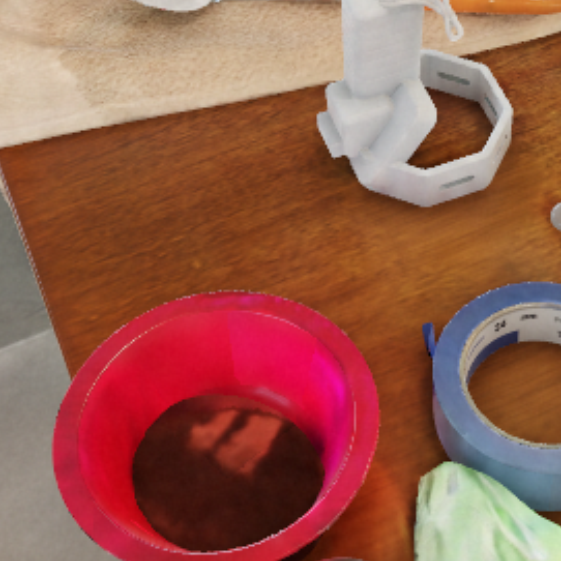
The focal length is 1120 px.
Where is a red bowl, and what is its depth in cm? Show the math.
Position in the image: (224, 431)
Opposite edges: (53, 435), (378, 435)
Size in the image = 378 - 53 = 325 px
Actual size ≈ 14.7 cm
Distance from the camera = focal length × actual size / size in the image = 1120 × 14.7 / 325 = 50.7 cm
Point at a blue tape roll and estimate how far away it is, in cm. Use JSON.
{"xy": [514, 307], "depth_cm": 56.0}
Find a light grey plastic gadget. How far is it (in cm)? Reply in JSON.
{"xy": [371, 116], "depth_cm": 60.0}
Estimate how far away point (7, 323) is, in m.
1.54
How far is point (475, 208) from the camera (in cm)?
62.9
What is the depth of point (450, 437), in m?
0.53
